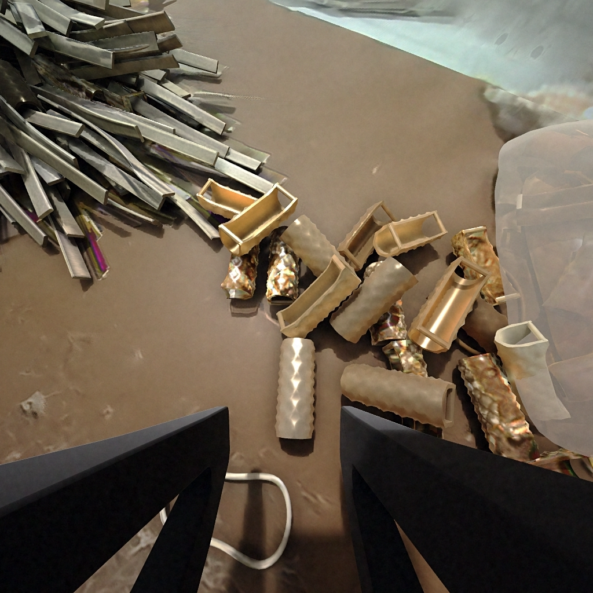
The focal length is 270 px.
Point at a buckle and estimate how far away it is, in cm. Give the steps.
Location: (442, 303)
Opposite edges: (423, 349), (472, 262)
Size in pixels = √((472 − 423)² + (349 − 262)²) = 100 px
Real size ≈ 3.6 cm
Depth = focal length × real size ÷ size in pixels = 270 × 3.6 ÷ 100 = 9.7 cm
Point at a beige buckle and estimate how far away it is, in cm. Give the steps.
Location: (293, 386)
Opposite edges: (293, 438), (296, 337)
Size in pixels = √((296 − 293)² + (438 − 337)²) = 101 px
Real size ≈ 3.4 cm
Depth = focal length × real size ÷ size in pixels = 270 × 3.4 ÷ 101 = 9.1 cm
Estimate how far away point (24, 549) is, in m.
0.02
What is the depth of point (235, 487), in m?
0.10
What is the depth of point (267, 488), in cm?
9.6
